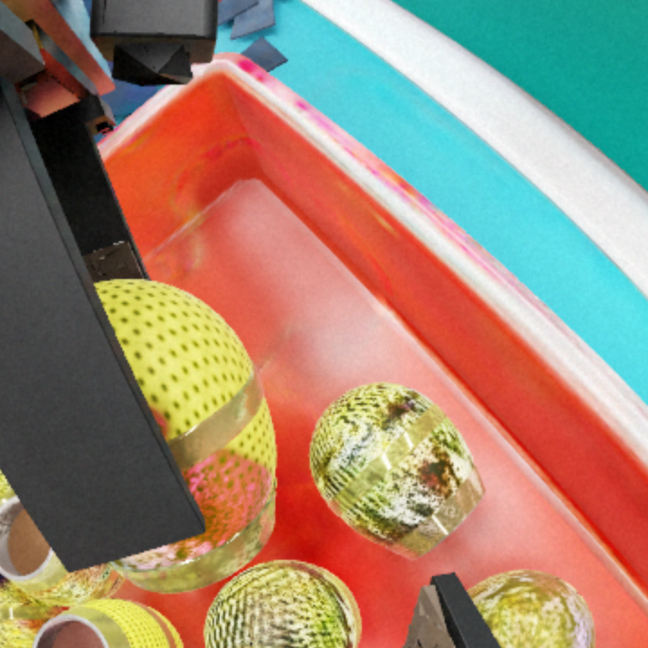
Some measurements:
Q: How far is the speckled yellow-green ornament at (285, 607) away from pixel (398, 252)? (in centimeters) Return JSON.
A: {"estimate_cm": 13.3}
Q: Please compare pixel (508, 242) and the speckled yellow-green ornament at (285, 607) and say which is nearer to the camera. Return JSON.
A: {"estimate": "speckled yellow-green ornament at (285, 607)"}
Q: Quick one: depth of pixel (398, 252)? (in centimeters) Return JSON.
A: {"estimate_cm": 21.5}
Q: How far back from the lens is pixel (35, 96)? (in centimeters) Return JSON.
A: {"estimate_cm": 12.7}
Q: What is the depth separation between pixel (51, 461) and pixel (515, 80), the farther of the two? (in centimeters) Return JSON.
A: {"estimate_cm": 20.8}
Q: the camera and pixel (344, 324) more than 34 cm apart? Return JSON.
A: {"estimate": false}
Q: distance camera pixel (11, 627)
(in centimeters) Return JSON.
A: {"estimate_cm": 20.0}
